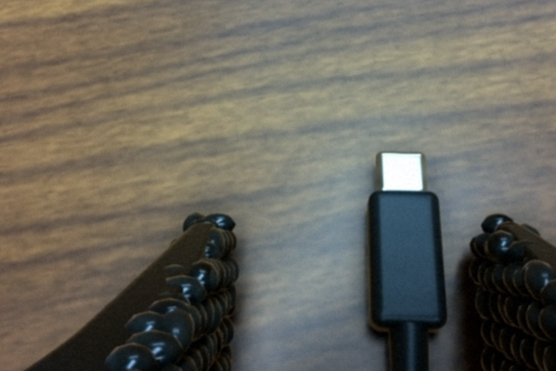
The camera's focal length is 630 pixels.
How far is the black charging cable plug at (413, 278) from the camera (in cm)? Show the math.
Real size ≈ 1.1 cm
Opposite edges: (368, 280), (444, 278)
Apparent size = √((444 − 368)² + (280 − 278)²) = 76 px
Depth = focal length × real size / apparent size = 630 × 1.1 / 76 = 9.1 cm
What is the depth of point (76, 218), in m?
0.10
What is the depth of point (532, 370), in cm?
7.0
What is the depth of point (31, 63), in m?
0.12
